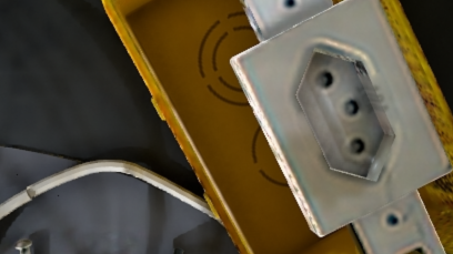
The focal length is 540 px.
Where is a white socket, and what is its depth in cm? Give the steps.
Position in the image: (349, 70)
Edge pixels: (266, 138), (409, 69)
Size in the image = sqrt((409 - 266)^2 + (138 - 69)^2) = 159 px
Actual size: about 3.8 cm
Depth = focal length * actual size / size in the image = 540 * 3.8 / 159 = 12.9 cm
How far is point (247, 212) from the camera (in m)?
0.181
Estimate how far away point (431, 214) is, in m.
0.165
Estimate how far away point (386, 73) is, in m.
0.129
